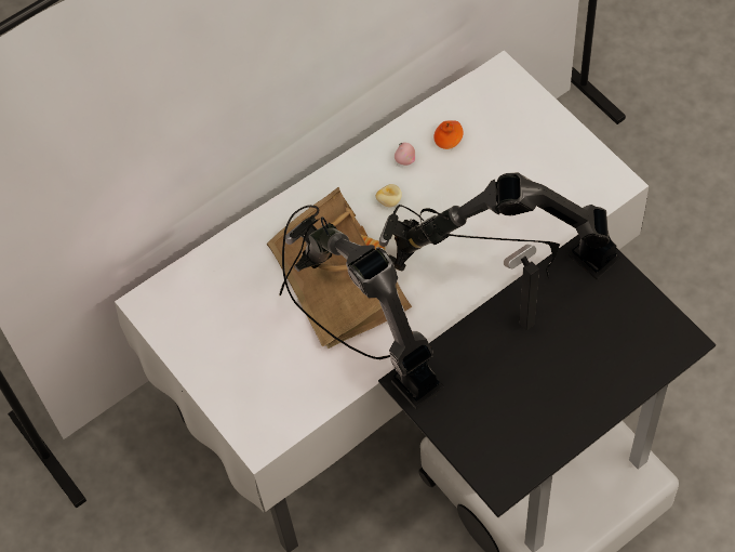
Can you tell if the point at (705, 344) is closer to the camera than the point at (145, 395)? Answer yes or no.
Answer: yes
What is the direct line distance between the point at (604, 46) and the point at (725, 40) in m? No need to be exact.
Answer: about 0.4 m
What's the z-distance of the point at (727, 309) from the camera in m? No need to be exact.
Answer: about 4.9 m
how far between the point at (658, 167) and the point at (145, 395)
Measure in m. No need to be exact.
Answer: about 1.9 m
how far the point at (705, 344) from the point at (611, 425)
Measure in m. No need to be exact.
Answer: about 0.3 m
